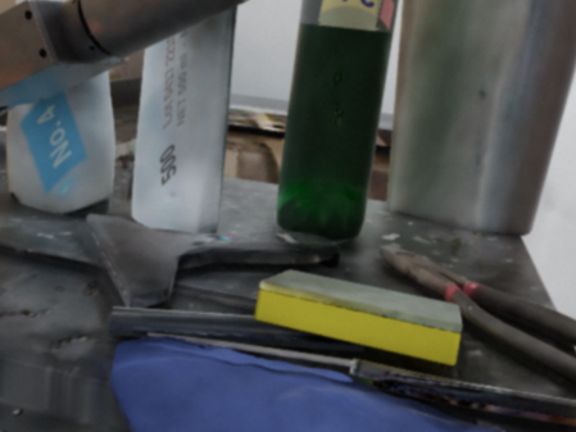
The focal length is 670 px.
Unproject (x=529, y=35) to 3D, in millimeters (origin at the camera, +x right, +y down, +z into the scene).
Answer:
(201, -153, 571)

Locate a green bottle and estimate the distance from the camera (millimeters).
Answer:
(326,98), 508 millimeters

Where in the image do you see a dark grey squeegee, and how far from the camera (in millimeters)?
[140, 248], 440 millimeters

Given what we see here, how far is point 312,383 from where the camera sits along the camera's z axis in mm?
316

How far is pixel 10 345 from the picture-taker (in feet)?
1.079

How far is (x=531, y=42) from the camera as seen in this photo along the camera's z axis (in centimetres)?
57.2

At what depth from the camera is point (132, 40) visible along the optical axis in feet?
1.266

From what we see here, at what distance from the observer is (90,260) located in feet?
1.434

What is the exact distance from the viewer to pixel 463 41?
0.590 m

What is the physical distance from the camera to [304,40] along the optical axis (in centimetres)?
51.3

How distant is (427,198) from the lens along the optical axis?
64.2 cm

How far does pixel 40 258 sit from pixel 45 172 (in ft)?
0.362

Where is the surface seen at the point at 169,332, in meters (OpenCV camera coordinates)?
(-0.061, 0.059, 0.345)

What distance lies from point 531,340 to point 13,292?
0.294 metres
